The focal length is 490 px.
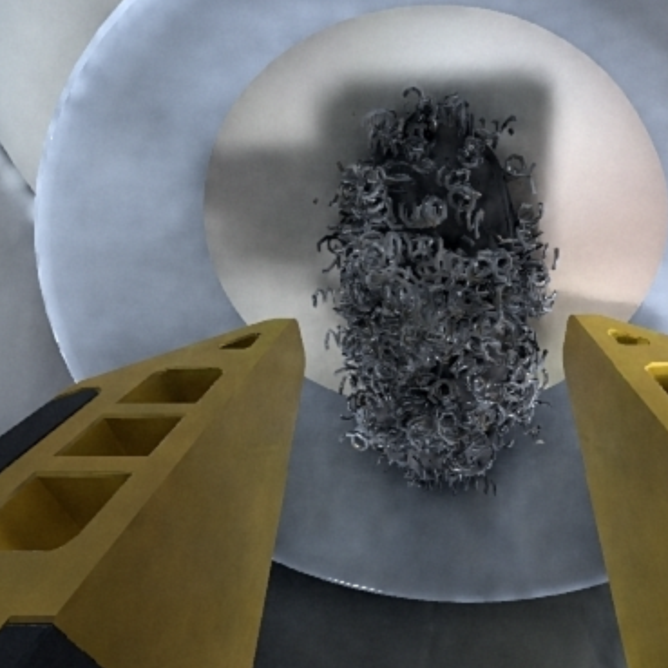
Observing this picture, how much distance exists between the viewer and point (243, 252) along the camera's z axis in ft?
0.398

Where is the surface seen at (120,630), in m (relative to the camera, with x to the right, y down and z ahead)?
(-0.018, 0.025, 0.058)

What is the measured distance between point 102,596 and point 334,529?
86 mm

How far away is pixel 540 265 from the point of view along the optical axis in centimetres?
10.2

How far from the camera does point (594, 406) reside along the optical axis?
0.082m

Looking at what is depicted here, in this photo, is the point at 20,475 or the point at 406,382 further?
the point at 406,382

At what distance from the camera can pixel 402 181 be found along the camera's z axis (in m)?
0.090

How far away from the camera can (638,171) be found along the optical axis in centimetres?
8.8

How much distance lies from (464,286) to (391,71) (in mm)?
45

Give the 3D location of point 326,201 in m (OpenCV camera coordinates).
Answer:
(0.000, -0.032, 0.108)

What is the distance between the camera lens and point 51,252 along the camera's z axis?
0.094 m

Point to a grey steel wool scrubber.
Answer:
[431, 337]

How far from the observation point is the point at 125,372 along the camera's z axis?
0.283 ft

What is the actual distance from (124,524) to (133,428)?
21mm

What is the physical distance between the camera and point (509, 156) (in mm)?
92
